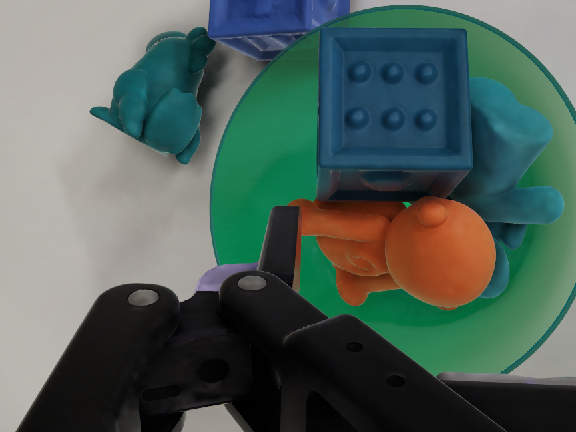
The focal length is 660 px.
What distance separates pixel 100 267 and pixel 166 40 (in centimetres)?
14.8

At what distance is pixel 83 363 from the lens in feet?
0.311

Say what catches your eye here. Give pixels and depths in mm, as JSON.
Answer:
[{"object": "teal toy", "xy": [149, 110], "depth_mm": 346}, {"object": "dark blue cube", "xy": [383, 86], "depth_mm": 238}]

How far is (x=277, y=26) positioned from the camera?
0.301m

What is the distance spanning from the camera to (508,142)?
9.54 inches

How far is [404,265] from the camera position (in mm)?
256

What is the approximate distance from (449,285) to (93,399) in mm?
184

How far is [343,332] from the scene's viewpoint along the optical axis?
0.311ft

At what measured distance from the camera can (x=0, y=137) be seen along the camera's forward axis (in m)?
0.450

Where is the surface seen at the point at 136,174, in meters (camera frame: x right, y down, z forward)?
(-0.092, -0.026, 0.402)

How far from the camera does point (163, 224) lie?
1.290 feet

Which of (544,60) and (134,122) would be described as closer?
(544,60)

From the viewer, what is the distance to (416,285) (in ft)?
0.843

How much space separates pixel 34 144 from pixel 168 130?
0.142 meters

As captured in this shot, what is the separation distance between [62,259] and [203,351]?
339mm

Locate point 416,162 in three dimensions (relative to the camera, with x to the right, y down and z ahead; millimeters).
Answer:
(45, -19, 229)

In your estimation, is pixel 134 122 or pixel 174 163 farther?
pixel 174 163

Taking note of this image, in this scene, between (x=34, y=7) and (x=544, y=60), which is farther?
(x=34, y=7)
